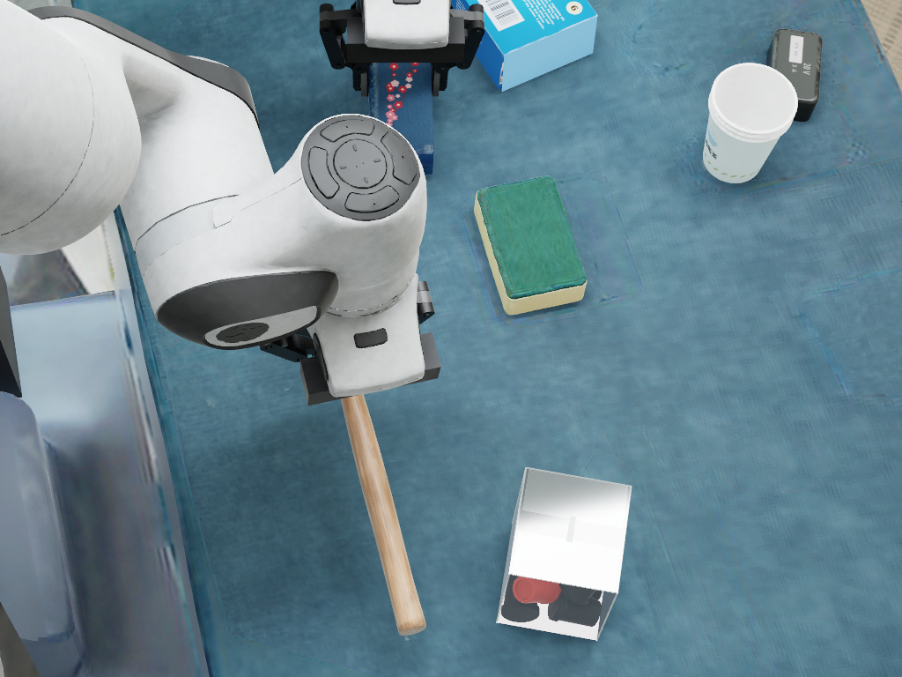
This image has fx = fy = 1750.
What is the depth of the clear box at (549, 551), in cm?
132.0
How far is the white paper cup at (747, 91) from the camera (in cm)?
151.5
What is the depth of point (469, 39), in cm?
144.6
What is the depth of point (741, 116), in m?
1.53
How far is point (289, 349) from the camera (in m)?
1.26
